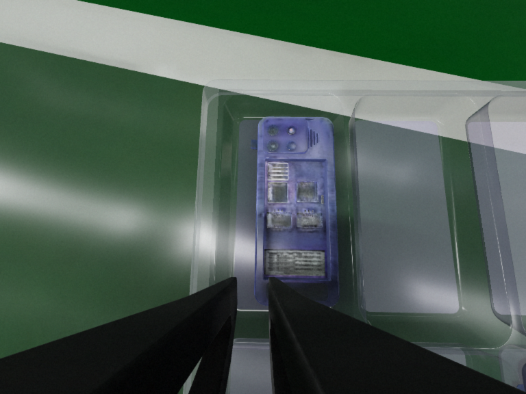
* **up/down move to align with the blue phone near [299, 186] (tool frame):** Up 0.041 meters
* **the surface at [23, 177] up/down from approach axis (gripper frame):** Up 0.047 meters
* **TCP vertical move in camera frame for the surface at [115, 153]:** Up
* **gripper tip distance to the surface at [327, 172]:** 0.091 meters
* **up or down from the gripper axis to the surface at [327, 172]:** Up
